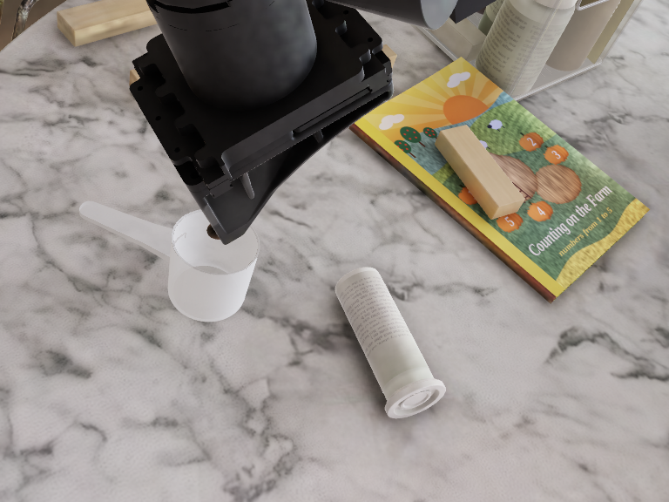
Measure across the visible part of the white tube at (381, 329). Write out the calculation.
Actual size ≈ 2.8 cm
Endpoints: (359, 341), (403, 319)
Size in the image = sqrt((403 - 359)^2 + (341 - 319)^2) = 49 px
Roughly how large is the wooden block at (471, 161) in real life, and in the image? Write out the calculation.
Actual size ≈ 7.7 cm
Endpoints: (447, 129), (510, 213)
Size in the image = sqrt((510 - 447)^2 + (213 - 129)^2) = 105 px
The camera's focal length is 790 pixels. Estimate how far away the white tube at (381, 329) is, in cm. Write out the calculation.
Depth = focal length * actual size / size in the image = 790 * 2.8 / 49 = 45.1 cm
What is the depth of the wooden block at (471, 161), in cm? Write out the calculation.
Depth = focal length * actual size / size in the image = 790 * 7.7 / 105 = 57.9 cm
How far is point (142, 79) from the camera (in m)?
0.340
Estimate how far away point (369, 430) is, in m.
0.429
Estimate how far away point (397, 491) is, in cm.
41.2
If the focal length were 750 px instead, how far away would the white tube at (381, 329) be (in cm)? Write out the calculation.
Depth = focal length * actual size / size in the image = 750 * 2.8 / 49 = 42.9 cm
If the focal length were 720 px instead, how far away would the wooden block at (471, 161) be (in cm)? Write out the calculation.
Depth = focal length * actual size / size in the image = 720 * 7.7 / 105 = 52.8 cm
